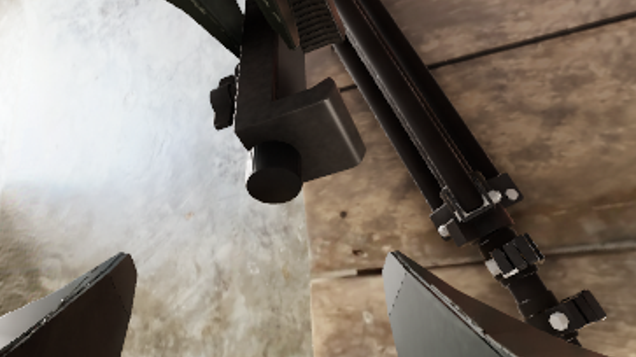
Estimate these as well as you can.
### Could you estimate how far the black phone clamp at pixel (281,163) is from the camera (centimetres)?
15 cm

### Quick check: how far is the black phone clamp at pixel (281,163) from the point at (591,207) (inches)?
10 in

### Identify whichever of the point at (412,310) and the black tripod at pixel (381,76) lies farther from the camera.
The black tripod at pixel (381,76)

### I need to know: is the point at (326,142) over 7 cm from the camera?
Yes

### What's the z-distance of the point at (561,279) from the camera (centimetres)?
34 cm

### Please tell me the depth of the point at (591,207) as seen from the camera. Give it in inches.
13 in

